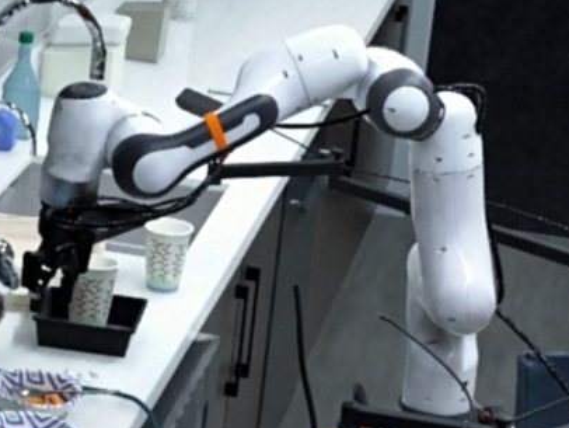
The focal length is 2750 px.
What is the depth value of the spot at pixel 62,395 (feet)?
14.1
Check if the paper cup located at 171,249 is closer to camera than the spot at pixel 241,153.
Yes
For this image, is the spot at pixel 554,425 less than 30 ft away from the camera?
Yes
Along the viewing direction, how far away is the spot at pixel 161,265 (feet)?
15.8
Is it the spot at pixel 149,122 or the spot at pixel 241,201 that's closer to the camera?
spot at pixel 149,122
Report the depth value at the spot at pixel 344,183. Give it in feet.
16.4
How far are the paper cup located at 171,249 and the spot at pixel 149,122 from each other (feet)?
2.7
